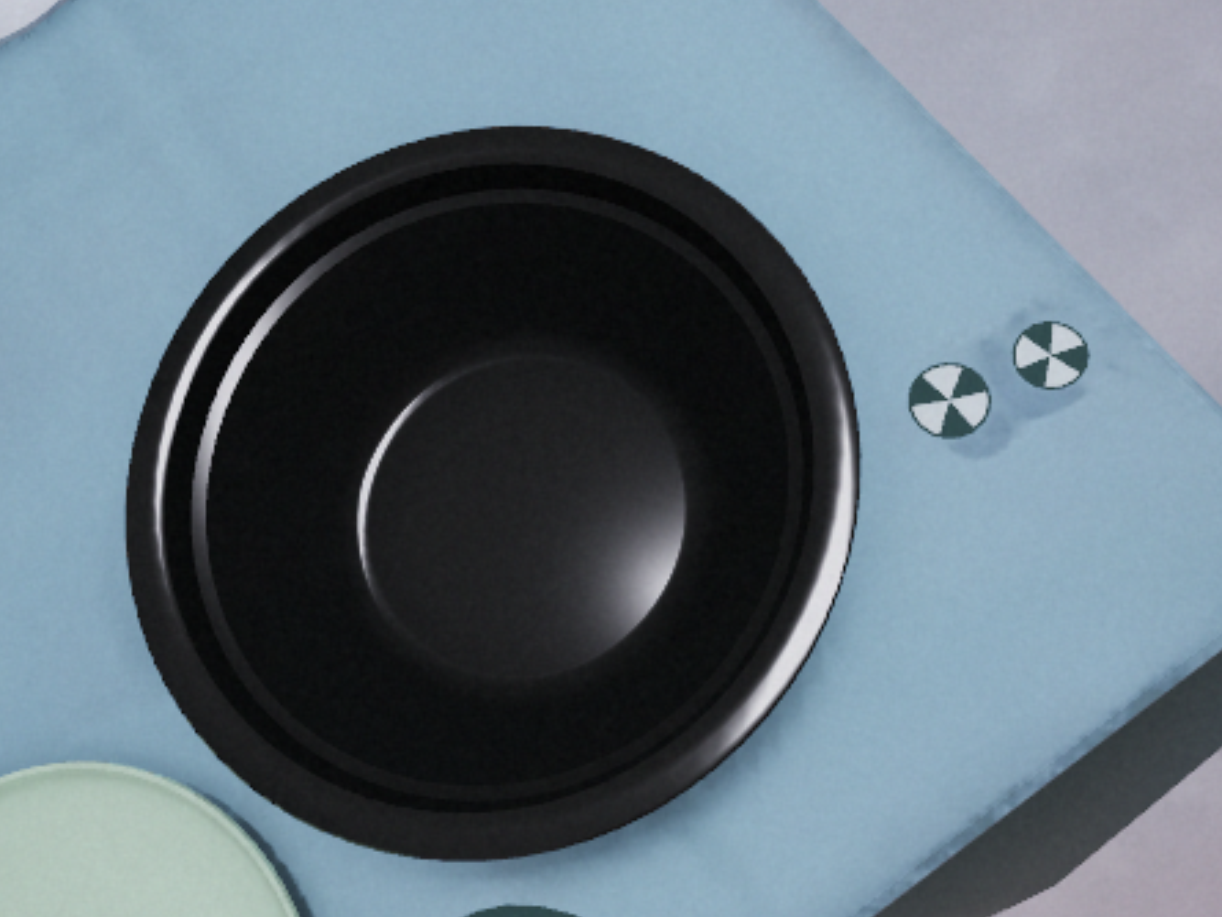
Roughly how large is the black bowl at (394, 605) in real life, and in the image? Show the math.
True size ≈ 15.9 cm
Opposite edges: (494, 126), (494, 859)
Size in pixels = 859 - 126 = 733 px
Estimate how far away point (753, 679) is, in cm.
17.9
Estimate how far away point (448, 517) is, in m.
0.242
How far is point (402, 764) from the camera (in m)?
0.200
